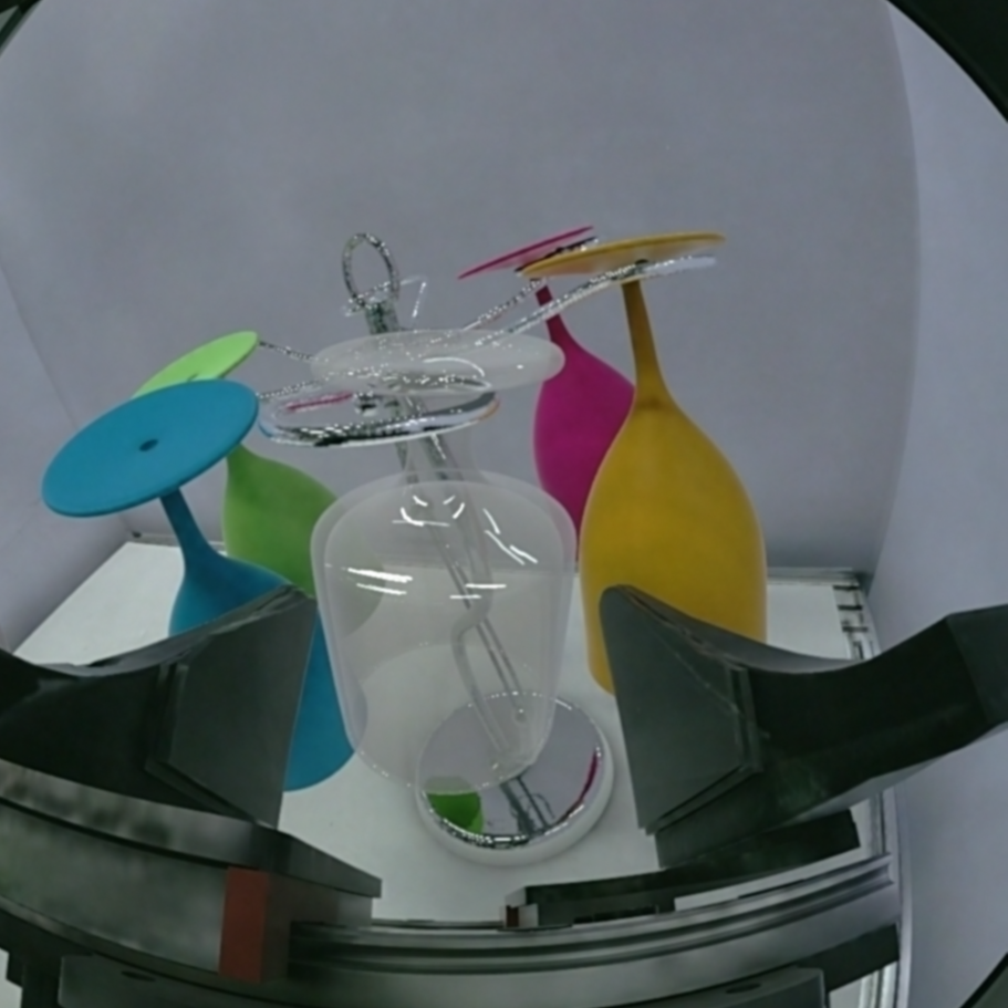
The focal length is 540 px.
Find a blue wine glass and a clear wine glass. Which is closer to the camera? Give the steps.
Blue wine glass: pixel (127, 453), depth ~ 14.7 cm
Clear wine glass: pixel (457, 678), depth ~ 11.6 cm
Compare the depths: 11.6 < 14.7
Answer: clear wine glass
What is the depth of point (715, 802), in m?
0.08
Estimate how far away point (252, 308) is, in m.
0.54
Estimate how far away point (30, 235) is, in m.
0.59
